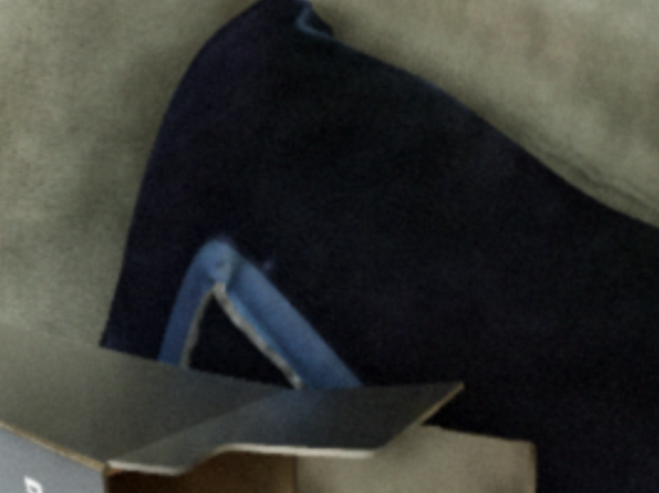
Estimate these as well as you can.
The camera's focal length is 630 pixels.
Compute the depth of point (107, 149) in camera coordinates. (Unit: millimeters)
332

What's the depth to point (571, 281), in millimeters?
174

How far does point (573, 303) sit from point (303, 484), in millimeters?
91

